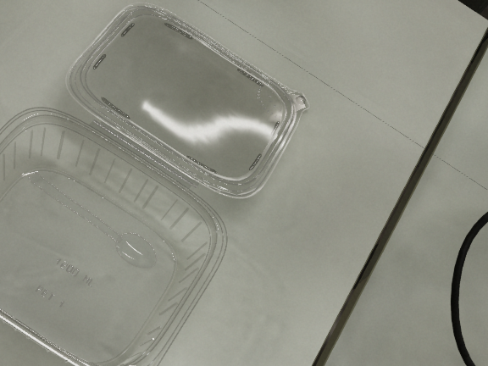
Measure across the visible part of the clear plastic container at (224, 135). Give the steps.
True size ~ 18.3 cm
Edges: (9, 119), (225, 253)
Size in pixels = sqrt((225 - 9)**2 + (253 - 119)**2) = 254 px
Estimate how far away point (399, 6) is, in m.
0.975
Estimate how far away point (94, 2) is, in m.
0.877
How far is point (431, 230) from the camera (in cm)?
88.0
